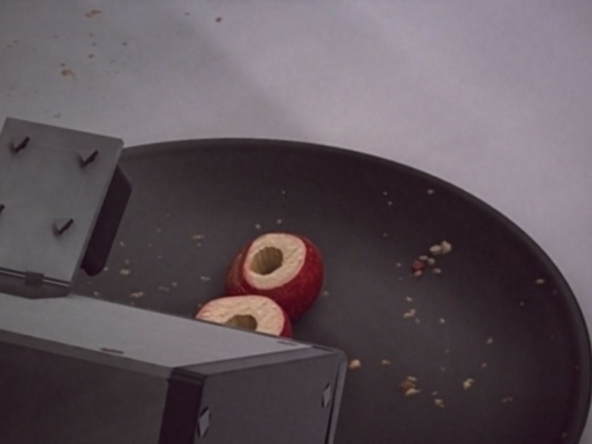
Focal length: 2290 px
How distant is the point at <82, 403> from the point at <375, 417>?
Options: 0.232 m | 0.146 m
Answer:
0.232 m
Camera distance of the point at <375, 417>?
Options: 0.615 m | 0.425 m
Answer:
0.615 m
Let me know the depth of the point at <175, 17>.
Options: 0.802 m | 0.491 m
Answer:
0.802 m
Tell me if the point at <239, 114> is beyond 1 m from the camera.
Options: No | Yes
Answer:
No
Let me know the depth of the point at <82, 403>.
Options: 0.391 m | 0.764 m
Answer:
0.391 m
Could you work out the distance between the point at <550, 149> and the point at <547, 94>?
Options: 0.017 m | 0.031 m
Answer:
0.031 m
i need the depth for the point at <550, 149>
Options: 0.169 m | 0.081 m | 0.728 m | 0.350 m
Answer:
0.728 m
depth of the point at <214, 220>
Options: 0.085 m | 0.170 m | 0.341 m | 0.683 m
Answer:
0.683 m
